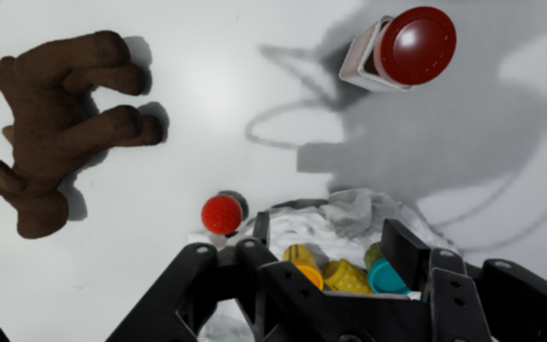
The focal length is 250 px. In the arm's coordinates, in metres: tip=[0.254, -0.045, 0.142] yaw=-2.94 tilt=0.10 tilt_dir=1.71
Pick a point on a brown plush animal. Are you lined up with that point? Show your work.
Brown plush animal: pixel (34, 89)
Going straight down, the gripper lands at: (304, 163)
Gap right in the picture ≈ -0.249 m
Gap up in the picture ≈ 0.068 m
Picture right, in the arm's axes = (cos(yaw), sin(yaw)) = (cos(-2.94), sin(-2.94)) = (-0.980, -0.200)
Picture up, in the arm's axes = (-sin(yaw), cos(yaw)) = (0.200, -0.980)
Move = gap right * picture right + gap up * picture up = -0.249 * (-0.980, -0.200) + 0.068 * (0.200, -0.980) = (0.258, -0.017) m
Goal = tip + move = (0.254, -0.045) + (0.258, -0.017) = (0.512, -0.062) m
Length of the move = sqrt(0.258^2 + (-0.017)^2) = 0.259 m
Lined up (within 0.02 m)? 0.259 >= 0.02, so no
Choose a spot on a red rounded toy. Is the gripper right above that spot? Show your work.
Red rounded toy: pixel (225, 221)
Going straight down, the gripper lands at: (304, 163)
Gap right in the picture ≈ -0.082 m
Gap up in the picture ≈ -0.057 m
Picture right, in the arm's axes = (cos(yaw), sin(yaw)) = (cos(-2.94), sin(-2.94)) = (-0.980, -0.200)
Picture up, in the arm's axes = (-sin(yaw), cos(yaw)) = (0.200, -0.980)
Move = gap right * picture right + gap up * picture up = -0.082 * (-0.980, -0.200) + (-0.057) * (0.200, -0.980) = (0.069, 0.072) m
Goal = tip + move = (0.254, -0.045) + (0.069, 0.072) = (0.323, 0.027) m
Length of the move = sqrt(0.069^2 + 0.072^2) = 0.100 m
Lined up (within 0.02 m)? 0.100 >= 0.02, so no
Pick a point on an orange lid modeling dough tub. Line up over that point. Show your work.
Orange lid modeling dough tub: pixel (300, 250)
Going straight down, the gripper lands at: (304, 163)
Gap right in the picture ≈ 0.002 m
Gap up in the picture ≈ -0.098 m
Picture right, in the arm's axes = (cos(yaw), sin(yaw)) = (cos(-2.94), sin(-2.94)) = (-0.980, -0.200)
Picture up, in the arm's axes = (-sin(yaw), cos(yaw)) = (0.200, -0.980)
Move = gap right * picture right + gap up * picture up = 0.002 * (-0.980, -0.200) + (-0.098) * (0.200, -0.980) = (-0.022, 0.096) m
Goal = tip + move = (0.254, -0.045) + (-0.022, 0.096) = (0.232, 0.051) m
Length of the move = sqrt((-0.022)^2 + 0.096^2) = 0.098 m
Lined up already (within 0.02 m)? 0.098 >= 0.02, so no
